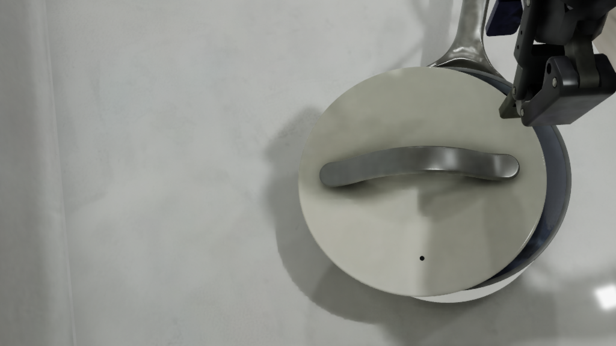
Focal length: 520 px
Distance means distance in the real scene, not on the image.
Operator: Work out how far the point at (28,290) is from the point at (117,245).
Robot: Approximately 103 mm.
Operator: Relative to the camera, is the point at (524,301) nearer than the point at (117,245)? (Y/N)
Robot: Y.
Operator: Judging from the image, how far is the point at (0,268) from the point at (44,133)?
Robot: Approximately 209 mm.
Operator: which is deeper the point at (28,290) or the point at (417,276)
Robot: The point at (28,290).
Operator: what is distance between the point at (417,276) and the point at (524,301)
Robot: Approximately 150 mm.
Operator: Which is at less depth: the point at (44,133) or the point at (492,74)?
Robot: The point at (492,74).
